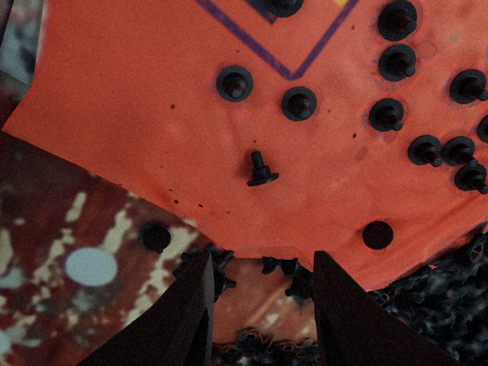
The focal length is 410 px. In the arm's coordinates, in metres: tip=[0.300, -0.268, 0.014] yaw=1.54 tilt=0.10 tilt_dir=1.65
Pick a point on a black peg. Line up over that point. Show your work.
Black peg: at (265, 171)
Where the gripper would land: (244, 159)
Offset right in the picture: about 0.007 m
Offset up in the picture: about -0.002 m
Picture right, in the arm's axes = (cos(yaw), sin(yaw)) = (cos(1.54), sin(1.54)) = (0.031, 1.000)
Picture up, in the arm's axes = (-sin(yaw), cos(yaw)) = (-1.000, 0.031)
Move = offset right * picture right + offset up * picture up = 0.007 * (0.031, 1.000) + (-0.002) * (-1.000, 0.031) = (0.002, 0.007) m
Target = tip + move = (0.300, -0.268) + (0.002, 0.007) = (0.302, -0.261) m
Length of the move = sqrt(0.002^2 + 0.007^2) = 0.007 m
Already lined up (within 0.02 m)? 0.007 < 0.02, so yes
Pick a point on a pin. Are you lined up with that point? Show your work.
Pin: at (468, 183)
Where the gripper would land: (244, 159)
Offset right in the picture: about 0.098 m
Offset up in the picture: about -0.016 m
Picture right, in the arm's axes = (cos(yaw), sin(yaw)) = (cos(1.54), sin(1.54)) = (0.031, 1.000)
Picture up, in the arm's axes = (-sin(yaw), cos(yaw)) = (-1.000, 0.031)
Move = offset right * picture right + offset up * picture up = 0.098 * (0.031, 1.000) + (-0.016) * (-1.000, 0.031) = (0.019, 0.098) m
Target = tip + move = (0.300, -0.268) + (0.019, 0.098) = (0.319, -0.170) m
Length of the move = sqrt(0.019^2 + 0.098^2) = 0.100 m
Lined up (within 0.02 m)? 0.100 >= 0.02, so no
